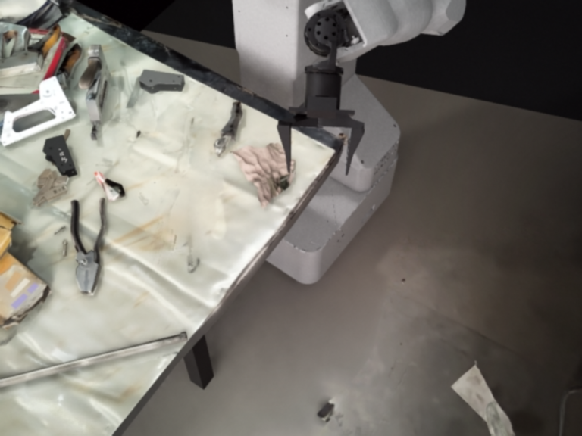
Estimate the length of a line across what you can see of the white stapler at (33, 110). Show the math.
True size ≈ 14.2 cm
Edge pixels: (3, 126), (65, 95)
Size in pixels = √((65 − 3)² + (126 − 95)²) = 69 px
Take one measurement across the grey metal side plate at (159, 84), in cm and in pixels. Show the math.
True size ≈ 9.9 cm
Edge pixels: (138, 80), (184, 86)
Size in pixels = √((184 − 138)² + (86 − 80)²) = 46 px
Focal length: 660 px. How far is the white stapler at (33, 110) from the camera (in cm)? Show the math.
Depth = focal length × true size / size in pixels = 660 × 14.2 / 69 = 135.8 cm
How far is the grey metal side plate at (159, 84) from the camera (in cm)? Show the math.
Depth = focal length × true size / size in pixels = 660 × 9.9 / 46 = 142.0 cm
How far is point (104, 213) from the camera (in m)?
1.277
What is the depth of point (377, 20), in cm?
107.9
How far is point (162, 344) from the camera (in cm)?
112.2
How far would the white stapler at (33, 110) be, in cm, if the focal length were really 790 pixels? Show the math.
Depth = focal length × true size / size in pixels = 790 × 14.2 / 69 = 162.6 cm
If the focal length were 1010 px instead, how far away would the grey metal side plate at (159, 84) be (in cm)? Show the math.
Depth = focal length × true size / size in pixels = 1010 × 9.9 / 46 = 217.4 cm
